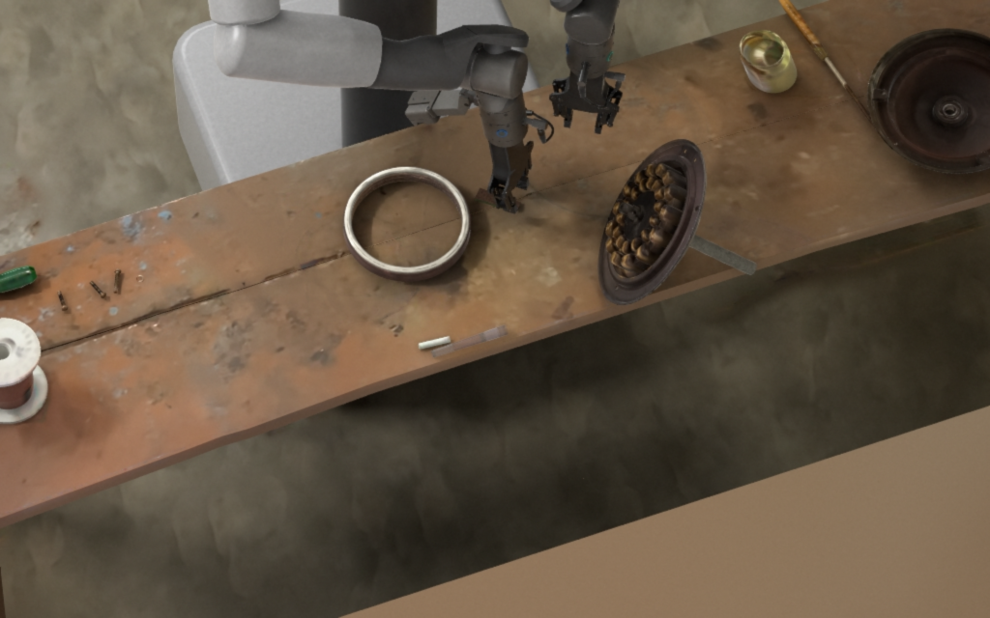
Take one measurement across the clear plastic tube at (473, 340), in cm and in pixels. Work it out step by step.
True span ≈ 10.1 cm
Endpoints: (432, 354), (507, 329)
Span in pixels = sqrt((507 - 432)^2 + (354 - 329)^2) = 79 px
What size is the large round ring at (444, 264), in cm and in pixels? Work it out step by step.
True span ≈ 16.4 cm
Endpoints: (343, 224), (470, 224)
Span in pixels = 470 - 343 = 127 px
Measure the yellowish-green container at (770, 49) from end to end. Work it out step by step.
True span ≈ 9.1 cm
Endpoints: (755, 30), (780, 92)
Span in pixels = sqrt((780 - 755)^2 + (92 - 30)^2) = 67 px
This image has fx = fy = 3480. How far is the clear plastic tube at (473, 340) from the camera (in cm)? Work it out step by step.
Depth = focal length * true span / span in pixels = 3480 * 10.1 / 79 = 444.9 cm
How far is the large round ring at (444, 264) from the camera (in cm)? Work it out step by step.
Depth = focal length * true span / span in pixels = 3480 * 16.4 / 127 = 449.4 cm
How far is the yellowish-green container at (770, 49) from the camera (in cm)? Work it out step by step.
Depth = focal length * true span / span in pixels = 3480 * 9.1 / 67 = 472.7 cm
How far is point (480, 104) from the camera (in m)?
4.304
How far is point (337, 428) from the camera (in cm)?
492.1
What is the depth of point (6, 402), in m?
4.315
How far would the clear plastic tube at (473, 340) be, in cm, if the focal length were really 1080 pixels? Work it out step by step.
Depth = focal length * true span / span in pixels = 1080 * 10.1 / 79 = 138.1 cm
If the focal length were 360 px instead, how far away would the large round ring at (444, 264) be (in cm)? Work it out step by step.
Depth = focal length * true span / span in pixels = 360 * 16.4 / 127 = 46.5 cm
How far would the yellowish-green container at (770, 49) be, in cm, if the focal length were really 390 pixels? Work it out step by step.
Depth = focal length * true span / span in pixels = 390 * 9.1 / 67 = 53.0 cm
